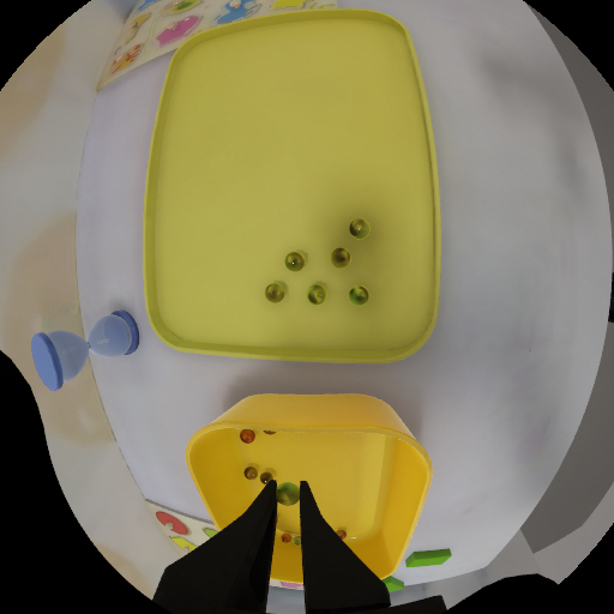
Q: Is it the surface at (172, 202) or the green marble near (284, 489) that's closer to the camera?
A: the green marble near (284, 489)
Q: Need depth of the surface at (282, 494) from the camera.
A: about 9.8cm
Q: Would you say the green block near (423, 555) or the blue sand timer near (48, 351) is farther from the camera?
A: the green block
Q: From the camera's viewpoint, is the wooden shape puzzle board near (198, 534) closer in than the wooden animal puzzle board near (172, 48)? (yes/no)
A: no
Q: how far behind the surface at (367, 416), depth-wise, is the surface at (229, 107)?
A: about 2.1cm
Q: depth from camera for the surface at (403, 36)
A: about 11.9cm
